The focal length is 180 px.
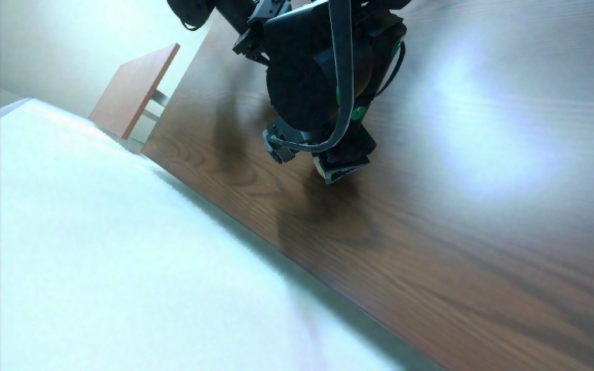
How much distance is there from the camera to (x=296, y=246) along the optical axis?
0.32m

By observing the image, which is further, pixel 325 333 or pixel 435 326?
pixel 325 333

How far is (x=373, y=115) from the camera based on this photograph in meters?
0.32

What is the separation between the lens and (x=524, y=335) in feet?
0.57

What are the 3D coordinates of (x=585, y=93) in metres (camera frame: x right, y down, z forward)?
(0.336, -0.108, 0.206)

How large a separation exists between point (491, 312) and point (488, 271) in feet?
0.13

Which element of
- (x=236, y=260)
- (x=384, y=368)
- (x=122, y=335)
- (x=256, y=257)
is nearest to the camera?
(x=122, y=335)

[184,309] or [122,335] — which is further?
[184,309]

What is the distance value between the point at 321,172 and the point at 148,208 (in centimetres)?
42.5

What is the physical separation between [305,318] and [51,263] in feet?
1.04

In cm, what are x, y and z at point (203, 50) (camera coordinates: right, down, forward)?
(-45.3, -65.6, 85.7)

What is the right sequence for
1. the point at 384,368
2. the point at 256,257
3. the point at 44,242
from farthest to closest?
1. the point at 256,257
2. the point at 384,368
3. the point at 44,242

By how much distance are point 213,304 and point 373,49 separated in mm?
321

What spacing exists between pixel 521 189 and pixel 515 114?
103 mm

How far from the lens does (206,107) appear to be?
2.157 ft

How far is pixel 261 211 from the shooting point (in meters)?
0.38

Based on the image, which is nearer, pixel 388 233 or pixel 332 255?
pixel 388 233

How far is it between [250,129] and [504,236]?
511 mm

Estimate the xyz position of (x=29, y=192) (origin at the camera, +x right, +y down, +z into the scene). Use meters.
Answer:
(-0.421, 0.010, 0.278)

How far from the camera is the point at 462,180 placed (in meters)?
0.23

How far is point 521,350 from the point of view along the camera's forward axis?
0.17 meters

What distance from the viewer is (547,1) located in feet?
0.82

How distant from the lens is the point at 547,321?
0.17 meters
